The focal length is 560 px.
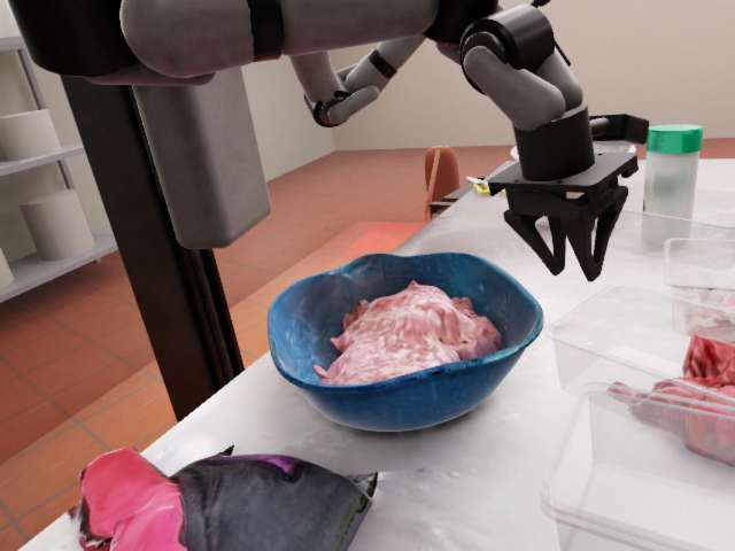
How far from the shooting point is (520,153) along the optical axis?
1.450ft

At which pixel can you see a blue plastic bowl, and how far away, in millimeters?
(422,403), 438 millimeters

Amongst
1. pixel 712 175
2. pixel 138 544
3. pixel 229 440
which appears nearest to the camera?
pixel 138 544

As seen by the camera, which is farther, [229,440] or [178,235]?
[178,235]

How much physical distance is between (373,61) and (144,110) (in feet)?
1.558

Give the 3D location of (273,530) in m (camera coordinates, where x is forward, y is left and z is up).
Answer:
(0.365, 0.061, -0.168)

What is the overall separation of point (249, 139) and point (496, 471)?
63.5cm

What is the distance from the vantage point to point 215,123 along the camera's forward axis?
77.4 cm

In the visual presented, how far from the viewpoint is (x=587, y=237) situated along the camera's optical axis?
434mm

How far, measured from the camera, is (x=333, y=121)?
42.35 inches

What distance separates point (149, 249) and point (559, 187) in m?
0.679

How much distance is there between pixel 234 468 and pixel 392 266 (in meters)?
0.293

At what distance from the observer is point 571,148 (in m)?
0.419

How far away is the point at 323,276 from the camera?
2.027ft

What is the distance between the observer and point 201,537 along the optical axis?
36.3 cm

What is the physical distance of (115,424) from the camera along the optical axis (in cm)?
187.2

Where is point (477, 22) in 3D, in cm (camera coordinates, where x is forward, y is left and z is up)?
(41.6, -8.2, 19.0)

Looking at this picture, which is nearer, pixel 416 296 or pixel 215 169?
pixel 416 296
